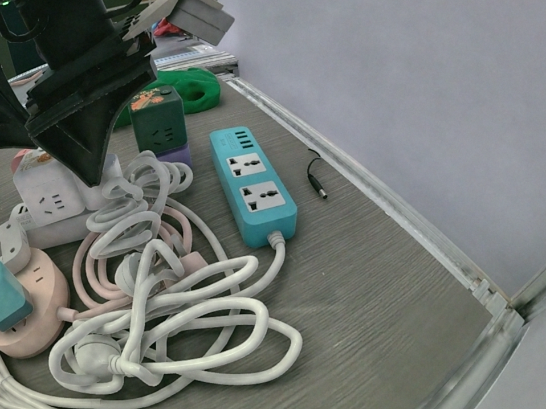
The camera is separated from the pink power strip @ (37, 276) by 19 cm.
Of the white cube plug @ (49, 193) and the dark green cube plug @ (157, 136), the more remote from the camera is the dark green cube plug.
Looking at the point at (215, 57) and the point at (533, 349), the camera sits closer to the point at (533, 349).
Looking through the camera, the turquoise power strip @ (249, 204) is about 26 cm away.
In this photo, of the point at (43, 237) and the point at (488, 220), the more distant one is the point at (488, 220).
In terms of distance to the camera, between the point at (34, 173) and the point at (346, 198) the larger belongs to the point at (346, 198).
